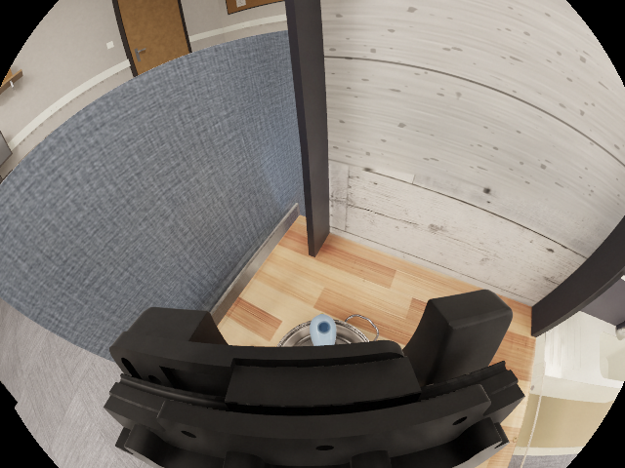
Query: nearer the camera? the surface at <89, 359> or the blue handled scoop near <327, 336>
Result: the blue handled scoop near <327, 336>
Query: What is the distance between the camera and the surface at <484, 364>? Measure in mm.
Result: 44 mm
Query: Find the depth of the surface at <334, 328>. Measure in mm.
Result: 207 mm
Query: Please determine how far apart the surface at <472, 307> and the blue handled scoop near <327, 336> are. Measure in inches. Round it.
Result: 7 in
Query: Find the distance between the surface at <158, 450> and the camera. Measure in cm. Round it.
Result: 2 cm
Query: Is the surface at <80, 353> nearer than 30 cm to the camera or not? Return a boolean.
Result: false
